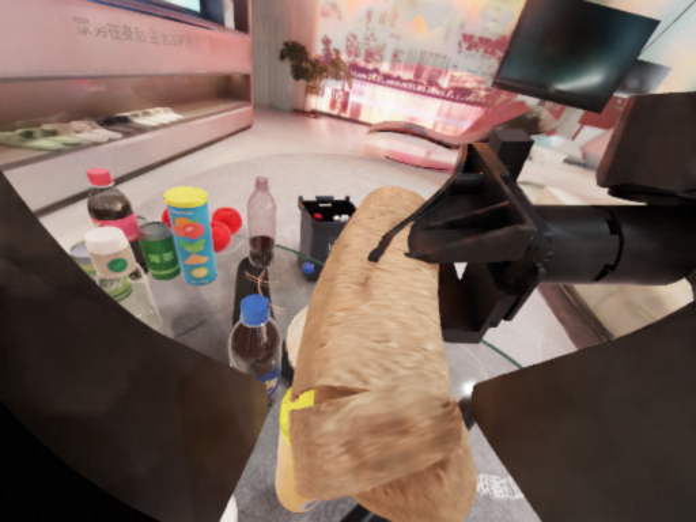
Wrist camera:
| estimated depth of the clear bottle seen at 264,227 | 60.1 centimetres |
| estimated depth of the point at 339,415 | 9.3 centimetres |
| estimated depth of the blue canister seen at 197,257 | 55.2 centimetres |
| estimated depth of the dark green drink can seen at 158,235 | 52.5 centimetres |
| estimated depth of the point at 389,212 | 16.9 centimetres |
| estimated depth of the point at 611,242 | 16.7 centimetres |
